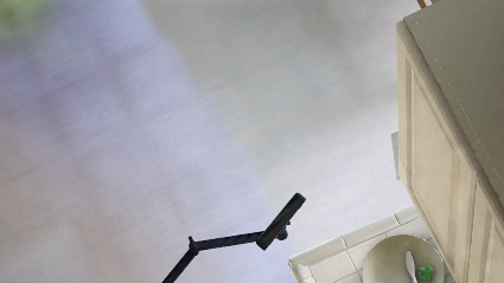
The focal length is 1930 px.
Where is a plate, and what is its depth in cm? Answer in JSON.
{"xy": [377, 265], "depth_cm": 509.5}
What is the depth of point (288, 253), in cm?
609.8
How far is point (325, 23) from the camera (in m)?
6.33
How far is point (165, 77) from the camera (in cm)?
628.5
